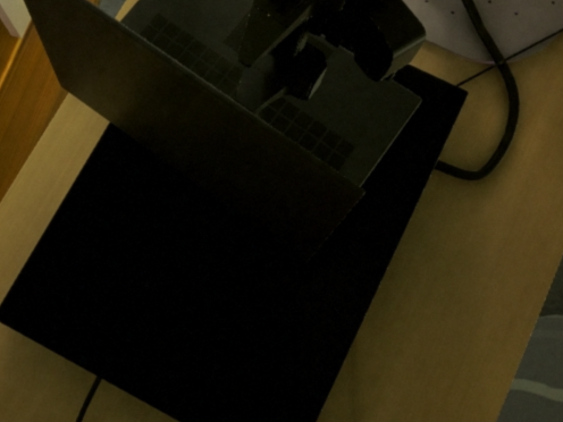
Depth-wise, of the spot at x=350, y=89 and the spot at x=308, y=172, the nearer is the spot at x=308, y=172.
Depth-wise, of the spot at x=347, y=23 and the spot at x=270, y=121, the nearer is the spot at x=347, y=23.
The distance between the camera and the spot at x=203, y=208 comes out to 26.7 in.
Looking through the camera, the spot at x=171, y=307 is about 25.5 in away.
The spot at x=304, y=373 sits 25.4 in from the camera.
